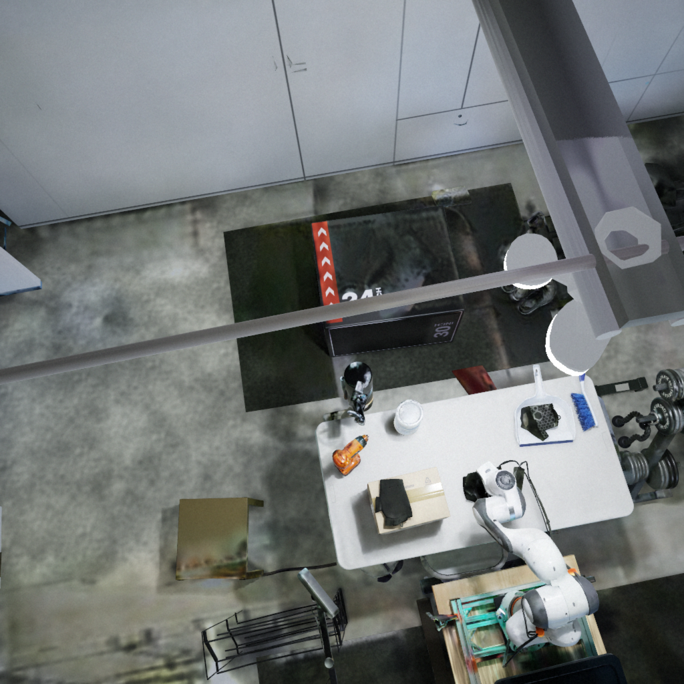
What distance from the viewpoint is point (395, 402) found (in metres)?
3.43

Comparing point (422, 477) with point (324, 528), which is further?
point (324, 528)

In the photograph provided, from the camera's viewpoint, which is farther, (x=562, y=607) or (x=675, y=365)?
(x=675, y=365)

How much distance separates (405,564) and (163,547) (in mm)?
1316

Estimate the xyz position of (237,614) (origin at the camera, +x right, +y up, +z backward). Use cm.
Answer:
(-54.8, -143.1, -308.2)

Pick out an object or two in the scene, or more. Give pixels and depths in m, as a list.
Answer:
- stool (224,520): 2.995 m
- black glove (400,507): 2.184 m
- wire rack (210,647): 2.387 m

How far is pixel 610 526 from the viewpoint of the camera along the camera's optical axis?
3.16 m

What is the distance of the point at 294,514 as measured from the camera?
10.632ft

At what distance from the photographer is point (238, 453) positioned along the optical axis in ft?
11.04

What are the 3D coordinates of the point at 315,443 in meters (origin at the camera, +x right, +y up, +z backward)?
(-0.151, -0.584, -3.367)

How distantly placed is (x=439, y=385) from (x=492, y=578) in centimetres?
124.9

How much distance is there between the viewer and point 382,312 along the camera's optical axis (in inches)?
121.25

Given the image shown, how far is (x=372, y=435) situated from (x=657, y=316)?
1661mm

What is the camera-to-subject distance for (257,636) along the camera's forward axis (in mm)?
3044

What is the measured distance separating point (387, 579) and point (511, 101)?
2433mm

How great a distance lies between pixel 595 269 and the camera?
1030 millimetres

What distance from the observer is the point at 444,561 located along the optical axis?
2.57 m

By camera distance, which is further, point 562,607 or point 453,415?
point 453,415
